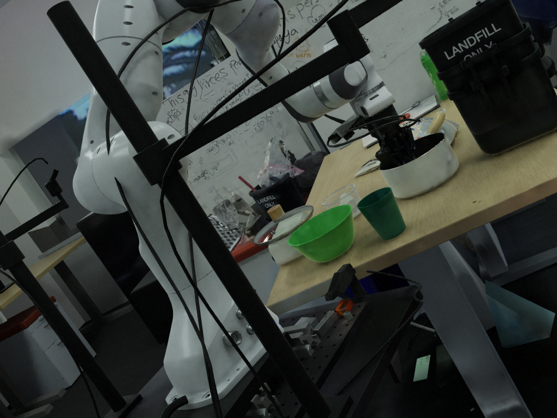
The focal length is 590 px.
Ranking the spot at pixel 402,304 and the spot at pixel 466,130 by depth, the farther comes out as the spot at pixel 466,130.
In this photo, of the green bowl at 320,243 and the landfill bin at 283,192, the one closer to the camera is the green bowl.
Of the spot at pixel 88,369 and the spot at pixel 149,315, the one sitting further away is the spot at pixel 149,315.
